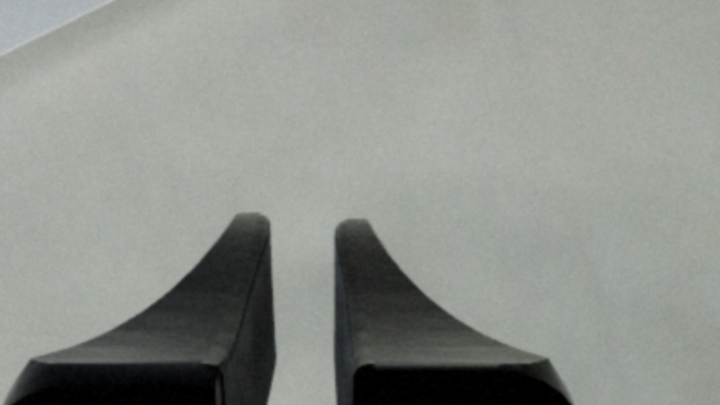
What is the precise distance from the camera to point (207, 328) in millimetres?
130

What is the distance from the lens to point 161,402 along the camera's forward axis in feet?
0.350

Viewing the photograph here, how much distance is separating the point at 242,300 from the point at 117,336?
0.021 m

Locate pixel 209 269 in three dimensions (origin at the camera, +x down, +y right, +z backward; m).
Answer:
(0.010, -0.022, -0.152)

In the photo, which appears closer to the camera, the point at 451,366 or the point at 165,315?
the point at 451,366

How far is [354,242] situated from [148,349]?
50mm

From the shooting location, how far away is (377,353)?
11.8 centimetres

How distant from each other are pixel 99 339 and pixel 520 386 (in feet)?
0.165

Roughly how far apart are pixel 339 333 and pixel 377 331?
31 mm

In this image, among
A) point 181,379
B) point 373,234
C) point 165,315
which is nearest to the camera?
point 181,379

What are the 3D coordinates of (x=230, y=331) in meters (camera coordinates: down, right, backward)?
(0.016, -0.016, -0.130)

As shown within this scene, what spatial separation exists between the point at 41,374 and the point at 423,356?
0.041 metres

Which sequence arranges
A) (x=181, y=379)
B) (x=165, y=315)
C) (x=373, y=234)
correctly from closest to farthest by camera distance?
1. (x=181, y=379)
2. (x=165, y=315)
3. (x=373, y=234)

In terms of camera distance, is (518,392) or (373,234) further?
(373,234)

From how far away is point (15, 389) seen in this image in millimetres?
110

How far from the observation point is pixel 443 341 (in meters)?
0.125

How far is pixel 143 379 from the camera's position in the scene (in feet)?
0.351

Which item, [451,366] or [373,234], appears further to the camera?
[373,234]

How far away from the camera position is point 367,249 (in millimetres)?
160

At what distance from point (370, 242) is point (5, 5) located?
91 millimetres

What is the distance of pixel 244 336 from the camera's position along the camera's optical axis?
13.7 cm

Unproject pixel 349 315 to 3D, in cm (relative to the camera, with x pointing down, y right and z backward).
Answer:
(1.5, -0.1, -13.8)

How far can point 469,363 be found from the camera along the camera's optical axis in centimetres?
11.2
